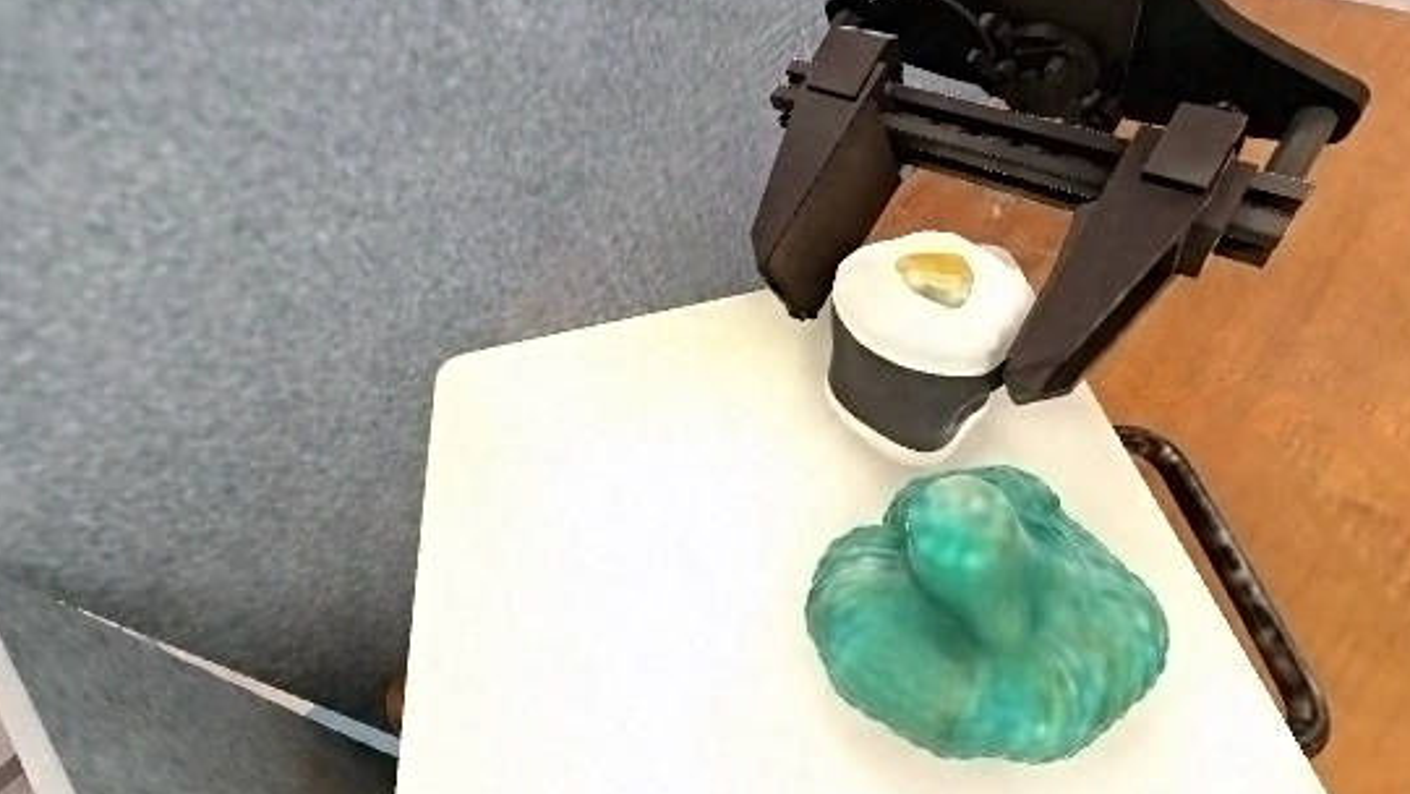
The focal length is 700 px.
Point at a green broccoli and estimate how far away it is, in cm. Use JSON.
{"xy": [983, 672], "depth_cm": 10.2}
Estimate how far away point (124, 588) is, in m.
0.18
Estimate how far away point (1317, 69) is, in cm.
11.2
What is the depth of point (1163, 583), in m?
0.13
